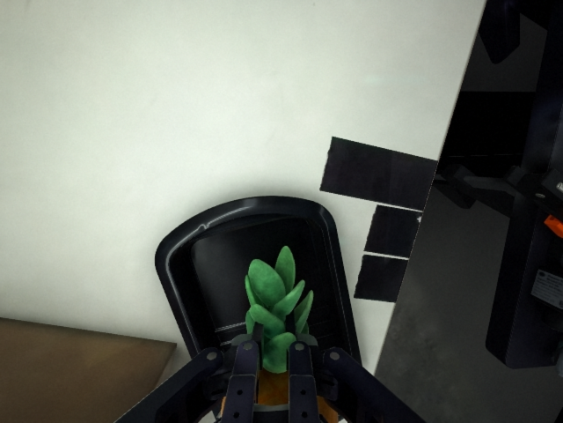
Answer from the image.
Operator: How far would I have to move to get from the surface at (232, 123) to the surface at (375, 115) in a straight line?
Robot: 126 mm
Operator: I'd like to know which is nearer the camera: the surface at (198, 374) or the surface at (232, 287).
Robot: the surface at (198, 374)
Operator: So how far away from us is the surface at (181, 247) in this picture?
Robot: 183 mm
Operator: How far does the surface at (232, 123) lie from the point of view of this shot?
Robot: 190 mm
